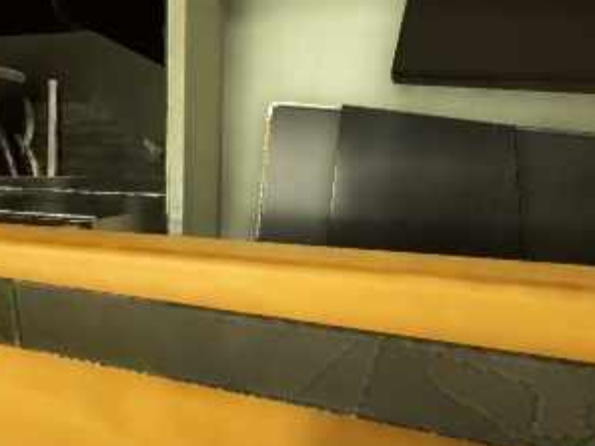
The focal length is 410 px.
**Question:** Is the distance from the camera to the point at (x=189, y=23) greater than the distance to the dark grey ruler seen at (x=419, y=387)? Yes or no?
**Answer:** Yes

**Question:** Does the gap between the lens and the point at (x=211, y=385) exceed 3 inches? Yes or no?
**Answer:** Yes

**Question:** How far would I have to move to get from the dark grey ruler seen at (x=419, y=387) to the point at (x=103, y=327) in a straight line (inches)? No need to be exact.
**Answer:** 4

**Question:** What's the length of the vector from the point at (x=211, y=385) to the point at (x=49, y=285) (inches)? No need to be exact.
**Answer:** 3

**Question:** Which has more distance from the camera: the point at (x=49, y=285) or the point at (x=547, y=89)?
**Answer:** point at (x=547, y=89)

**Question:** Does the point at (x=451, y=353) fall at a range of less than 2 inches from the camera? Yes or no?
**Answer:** No

